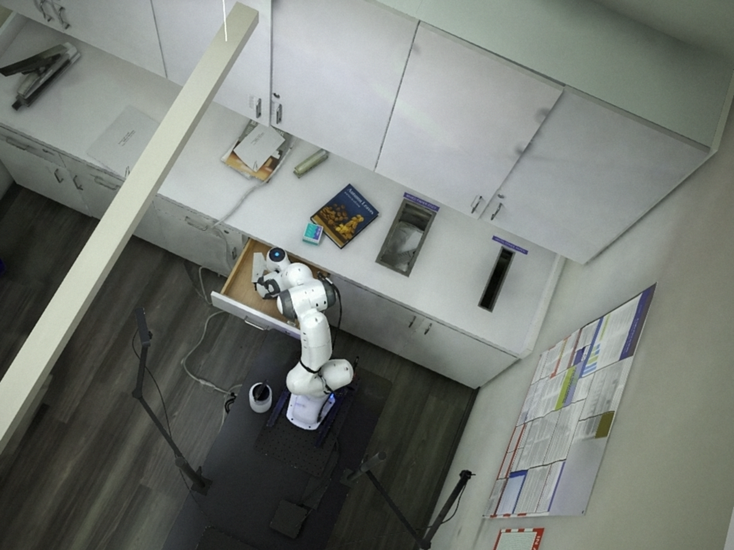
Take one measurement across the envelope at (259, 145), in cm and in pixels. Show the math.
Physical size ~ 14.6 cm
Endpoints: (248, 134), (270, 156)
Size in pixels = sqrt((270 - 248)**2 + (156 - 134)**2) = 31 px
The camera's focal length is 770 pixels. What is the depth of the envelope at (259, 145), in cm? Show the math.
Depth = focal length * physical size / size in pixels = 770 * 14.6 / 31 = 362.6 cm
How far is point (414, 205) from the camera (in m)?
3.52
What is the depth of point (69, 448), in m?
3.81
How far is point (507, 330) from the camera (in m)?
3.38
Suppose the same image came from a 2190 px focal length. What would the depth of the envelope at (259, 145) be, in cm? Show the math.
Depth = focal length * physical size / size in pixels = 2190 * 14.6 / 31 = 1031.4 cm
